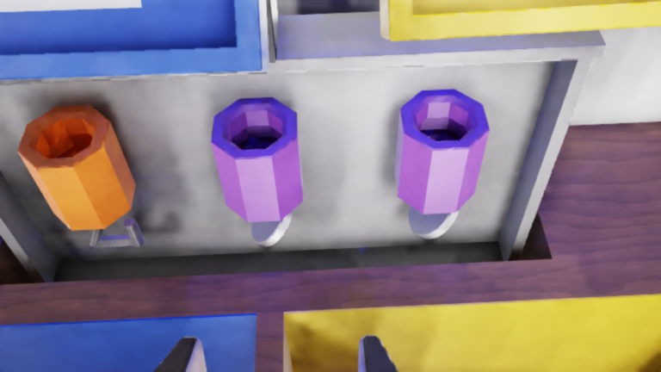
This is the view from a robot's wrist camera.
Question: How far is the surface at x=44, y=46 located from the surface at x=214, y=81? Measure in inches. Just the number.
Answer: 2.3

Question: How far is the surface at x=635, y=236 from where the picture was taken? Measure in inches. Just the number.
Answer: 6.2

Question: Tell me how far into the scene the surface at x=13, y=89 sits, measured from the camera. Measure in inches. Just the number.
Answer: 5.2

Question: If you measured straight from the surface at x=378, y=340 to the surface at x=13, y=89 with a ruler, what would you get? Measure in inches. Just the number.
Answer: 3.5

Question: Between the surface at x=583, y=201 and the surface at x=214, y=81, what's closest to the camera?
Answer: surface at x=214, y=81

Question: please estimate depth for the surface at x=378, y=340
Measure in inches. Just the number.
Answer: 4.0

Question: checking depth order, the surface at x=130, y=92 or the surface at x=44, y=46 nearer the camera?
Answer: surface at x=44, y=46

